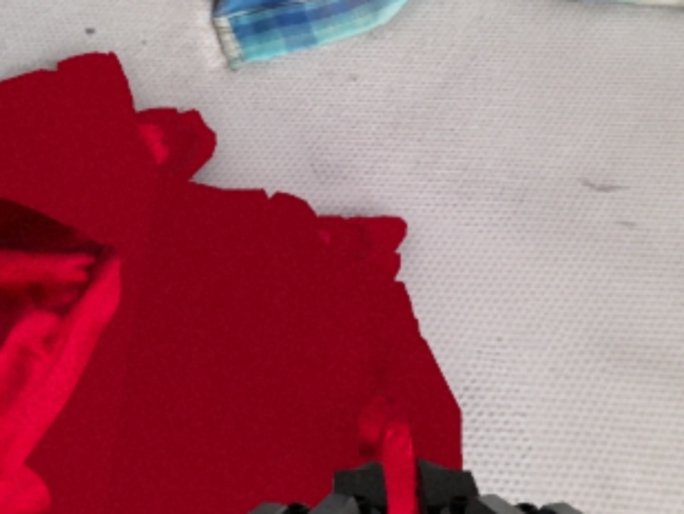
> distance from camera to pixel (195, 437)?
The depth is 25.7 centimeters.
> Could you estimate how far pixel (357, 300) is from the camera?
Estimated at 25.9 centimeters.
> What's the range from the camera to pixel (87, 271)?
That's 30.3 centimeters.
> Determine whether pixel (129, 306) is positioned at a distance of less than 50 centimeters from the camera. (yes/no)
yes
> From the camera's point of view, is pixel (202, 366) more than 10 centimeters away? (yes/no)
yes
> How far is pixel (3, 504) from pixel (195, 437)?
Just about 6.9 centimeters.
